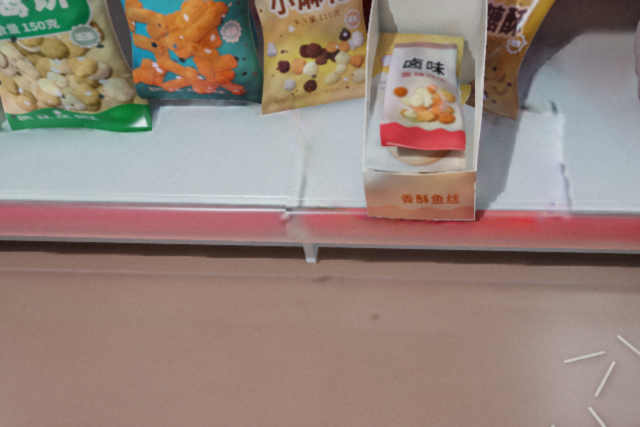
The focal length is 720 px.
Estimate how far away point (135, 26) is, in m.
0.750
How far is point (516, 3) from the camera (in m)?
0.769
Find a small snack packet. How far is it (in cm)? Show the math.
Pixel: (431, 91)
Endpoints: (385, 95), (459, 95)
Apparent size = 459 − 385 = 74 px
Real size ≈ 7.0 cm
Distance from the camera = focal length × real size ÷ apparent size = 720 × 7.0 ÷ 74 = 68.1 cm
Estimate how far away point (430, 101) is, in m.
0.671
